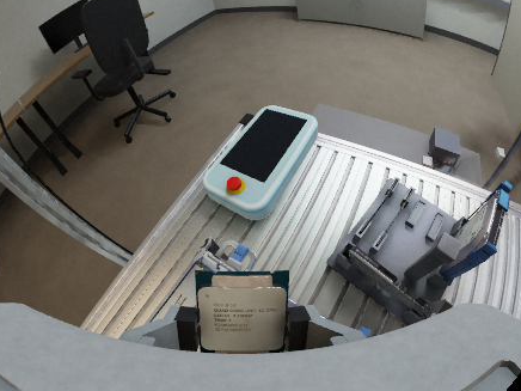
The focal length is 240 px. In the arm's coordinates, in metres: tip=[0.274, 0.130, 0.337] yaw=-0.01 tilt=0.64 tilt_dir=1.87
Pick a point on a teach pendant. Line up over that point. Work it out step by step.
Teach pendant: at (249, 182)
Going straight down, the gripper lands at: (280, 325)
Offset right in the image ≈ -0.038 m
Offset up in the image ≈ 0.249 m
Image right, in the arm's axes = (cos(yaw), sin(yaw)) = (cos(-0.01), sin(-0.01)) = (1.000, -0.010)
Image up, in the arm's axes = (-sin(yaw), cos(yaw)) = (0.010, 1.000)
Move = offset right · image right + offset up · image up = -0.038 · (1.000, -0.010) + 0.249 · (0.010, 1.000) = (-0.036, 0.249) m
Goal = tip + move = (0.274, 0.130) + (-0.036, 0.249) = (0.238, 0.379) m
Distance to move = √((-0.036)² + 0.249²) = 0.252 m
Lined up already (within 0.02 m)? 0.252 ≥ 0.02, so no
